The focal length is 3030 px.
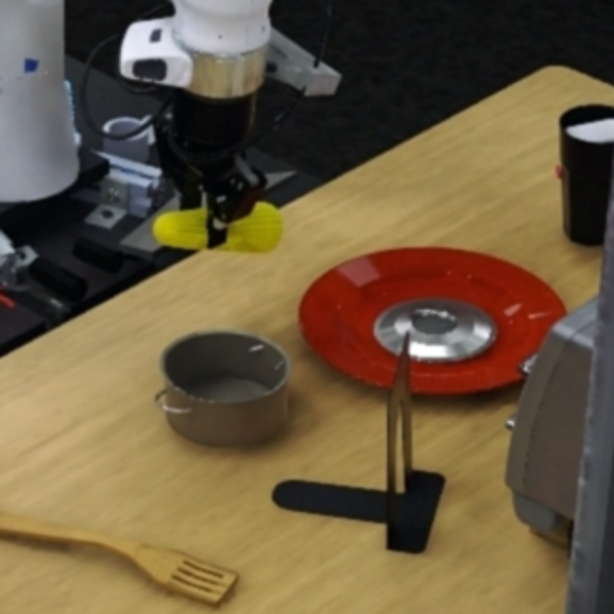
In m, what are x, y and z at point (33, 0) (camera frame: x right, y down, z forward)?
(-0.277, -0.309, 3.051)

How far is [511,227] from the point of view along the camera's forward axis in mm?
3081

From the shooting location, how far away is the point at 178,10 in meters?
2.682

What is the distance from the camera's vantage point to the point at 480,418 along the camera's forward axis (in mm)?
2793

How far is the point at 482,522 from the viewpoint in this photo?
265.8cm

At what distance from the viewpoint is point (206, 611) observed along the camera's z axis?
8.350 ft

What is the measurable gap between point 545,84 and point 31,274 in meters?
0.640

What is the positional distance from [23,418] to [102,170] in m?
0.512

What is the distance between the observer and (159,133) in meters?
2.811

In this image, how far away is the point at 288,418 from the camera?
2.787 meters

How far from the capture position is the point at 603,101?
3311 millimetres

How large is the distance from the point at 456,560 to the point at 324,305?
39.4cm

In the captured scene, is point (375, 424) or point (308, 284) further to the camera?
point (308, 284)

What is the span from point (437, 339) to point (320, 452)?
20.1 cm

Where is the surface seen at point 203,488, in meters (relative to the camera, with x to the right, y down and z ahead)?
(-0.092, 0.161, 2.693)
